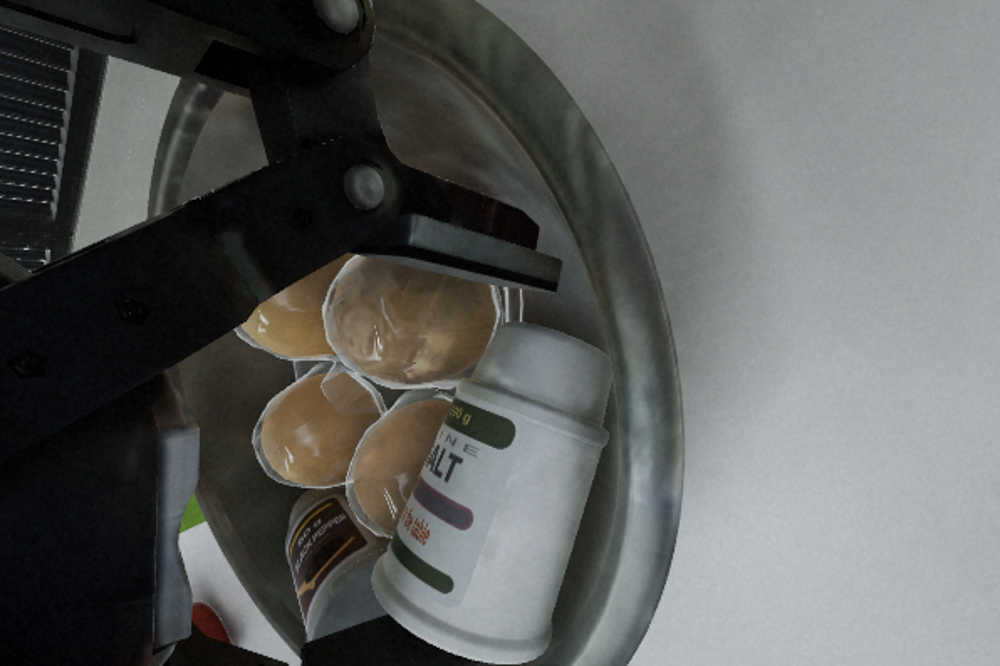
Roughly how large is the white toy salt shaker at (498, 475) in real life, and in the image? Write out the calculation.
Real span ≈ 6.7 cm
Opposite edges: (448, 652), (541, 327)
Span in pixels = √((541 - 448)² + (652 - 327)²) = 338 px
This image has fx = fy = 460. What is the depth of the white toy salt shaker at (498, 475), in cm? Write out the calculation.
Depth = focal length · real span / span in pixels = 460 · 6.7 / 338 = 9.1 cm
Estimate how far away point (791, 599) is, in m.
0.14
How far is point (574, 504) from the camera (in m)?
0.10
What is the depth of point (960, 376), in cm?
10.6
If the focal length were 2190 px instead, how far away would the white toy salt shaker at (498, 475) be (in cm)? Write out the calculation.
Depth = focal length · real span / span in pixels = 2190 · 6.7 / 338 = 43.4 cm
